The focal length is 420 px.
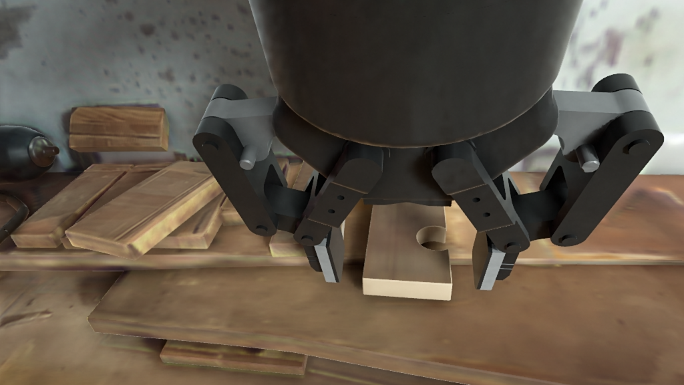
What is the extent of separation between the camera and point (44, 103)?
312 millimetres

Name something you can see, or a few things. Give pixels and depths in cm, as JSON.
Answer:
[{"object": "wood offcut", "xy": [174, 192], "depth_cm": 26.0}]

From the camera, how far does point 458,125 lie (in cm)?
8.5

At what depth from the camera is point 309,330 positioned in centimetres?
20.4

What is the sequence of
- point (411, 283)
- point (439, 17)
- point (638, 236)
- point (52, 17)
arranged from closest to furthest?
1. point (439, 17)
2. point (411, 283)
3. point (638, 236)
4. point (52, 17)

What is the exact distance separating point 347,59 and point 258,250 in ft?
0.620

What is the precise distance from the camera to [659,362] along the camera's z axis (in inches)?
6.87

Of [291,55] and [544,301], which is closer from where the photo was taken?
[291,55]

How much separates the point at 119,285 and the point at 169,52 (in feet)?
0.506

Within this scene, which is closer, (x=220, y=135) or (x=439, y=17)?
(x=439, y=17)

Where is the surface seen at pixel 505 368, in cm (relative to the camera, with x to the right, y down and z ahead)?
(6.9, 7.5, 17.7)

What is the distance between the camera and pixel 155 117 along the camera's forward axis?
11.93 inches

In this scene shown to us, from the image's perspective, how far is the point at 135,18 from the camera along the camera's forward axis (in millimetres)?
273

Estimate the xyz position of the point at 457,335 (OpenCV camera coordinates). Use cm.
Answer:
(5.3, 6.6, 19.4)

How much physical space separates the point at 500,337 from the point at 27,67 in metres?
0.351

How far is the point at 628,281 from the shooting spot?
216 millimetres

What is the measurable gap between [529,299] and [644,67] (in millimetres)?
174

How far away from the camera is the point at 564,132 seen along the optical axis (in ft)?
0.405
